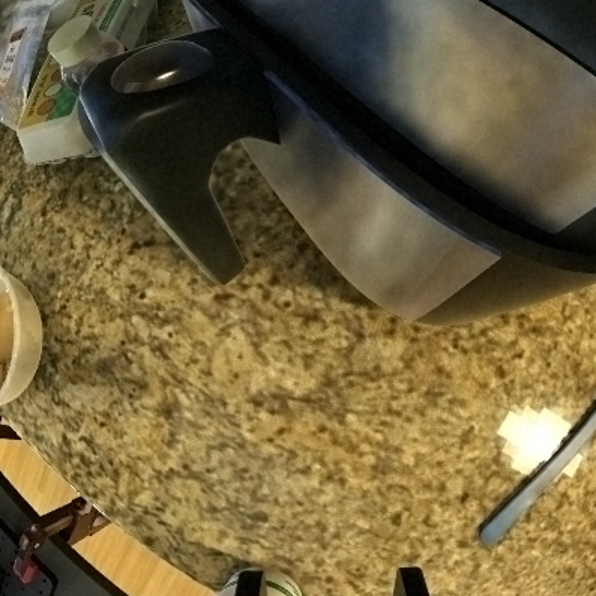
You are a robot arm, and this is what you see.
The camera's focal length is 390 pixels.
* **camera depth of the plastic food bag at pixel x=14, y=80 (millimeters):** 329
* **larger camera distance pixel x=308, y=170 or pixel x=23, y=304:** pixel x=23, y=304
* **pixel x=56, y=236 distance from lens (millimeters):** 323
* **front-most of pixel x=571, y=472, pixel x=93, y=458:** pixel x=571, y=472
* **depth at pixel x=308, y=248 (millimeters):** 292
